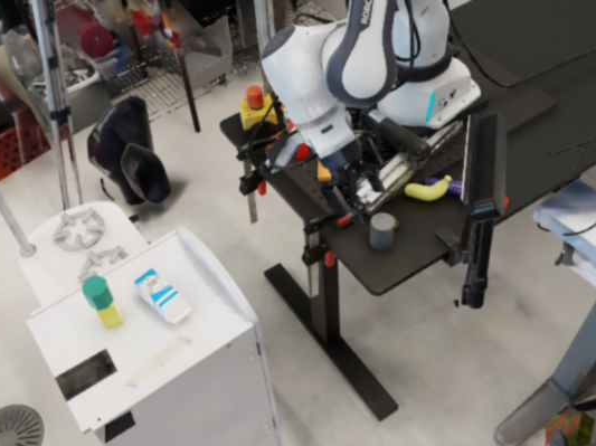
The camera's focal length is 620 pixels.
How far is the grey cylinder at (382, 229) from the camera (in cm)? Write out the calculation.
Real size: about 7.1 cm
Endpoints: (382, 213), (382, 250)
Apparent size = 250 - 213 = 37 px
Depth = focal length * real size / apparent size = 620 * 7.1 / 37 = 119.0 cm
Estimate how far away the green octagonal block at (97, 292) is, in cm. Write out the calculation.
Real size: about 5.4 cm
Endpoints: (89, 277), (105, 308)
Apparent size = sqrt((105 - 89)^2 + (308 - 277)^2) = 35 px
Depth = focal length * real size / apparent size = 620 * 5.4 / 35 = 95.7 cm
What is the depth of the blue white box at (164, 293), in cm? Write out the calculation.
Real size: about 4.7 cm
Endpoints: (152, 306), (172, 286)
Apparent size = sqrt((172 - 152)^2 + (306 - 286)^2) = 28 px
Depth = focal length * real size / apparent size = 620 * 4.7 / 28 = 104.1 cm
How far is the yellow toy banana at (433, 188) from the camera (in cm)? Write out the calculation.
Real size: about 8.2 cm
Endpoints: (407, 195), (448, 185)
Apparent size = sqrt((448 - 407)^2 + (195 - 185)^2) = 42 px
Depth = focal length * real size / apparent size = 620 * 8.2 / 42 = 121.0 cm
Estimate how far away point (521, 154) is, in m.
1.318
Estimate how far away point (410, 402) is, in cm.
172.9
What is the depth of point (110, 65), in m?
2.651
